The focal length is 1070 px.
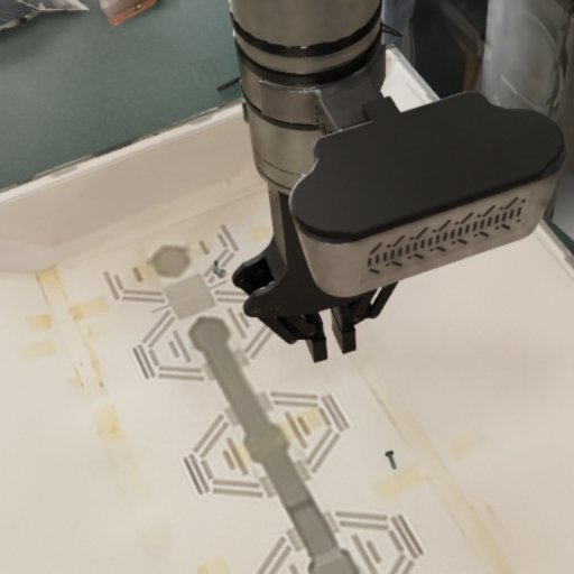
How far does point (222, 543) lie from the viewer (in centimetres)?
55.9

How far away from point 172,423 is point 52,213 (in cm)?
17.0

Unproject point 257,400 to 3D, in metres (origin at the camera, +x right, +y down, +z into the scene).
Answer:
(-0.017, 0.065, 0.612)

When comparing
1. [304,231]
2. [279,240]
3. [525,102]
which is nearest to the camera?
[304,231]

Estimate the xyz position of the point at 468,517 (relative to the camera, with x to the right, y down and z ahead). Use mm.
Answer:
(94, 120, 557)

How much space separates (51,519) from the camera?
0.56 metres

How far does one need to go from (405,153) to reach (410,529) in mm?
253

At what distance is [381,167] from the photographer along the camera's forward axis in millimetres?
369

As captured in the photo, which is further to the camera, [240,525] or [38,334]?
[38,334]

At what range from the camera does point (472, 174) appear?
36.4cm

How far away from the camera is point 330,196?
36.3cm

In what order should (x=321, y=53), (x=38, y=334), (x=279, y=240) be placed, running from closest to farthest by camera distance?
(x=321, y=53)
(x=279, y=240)
(x=38, y=334)

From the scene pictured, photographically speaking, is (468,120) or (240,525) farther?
(240,525)

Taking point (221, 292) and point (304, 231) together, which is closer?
point (304, 231)

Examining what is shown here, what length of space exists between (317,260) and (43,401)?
0.980ft

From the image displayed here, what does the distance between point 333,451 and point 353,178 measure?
0.26 metres

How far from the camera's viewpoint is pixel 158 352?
639 millimetres

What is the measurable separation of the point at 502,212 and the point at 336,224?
0.06 meters

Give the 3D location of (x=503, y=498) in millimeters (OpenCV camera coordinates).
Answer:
(113, 110, 557)

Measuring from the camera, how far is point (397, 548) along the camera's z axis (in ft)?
1.80

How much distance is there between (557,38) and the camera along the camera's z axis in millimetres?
1453

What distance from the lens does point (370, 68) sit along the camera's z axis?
407mm

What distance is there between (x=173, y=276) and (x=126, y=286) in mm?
30
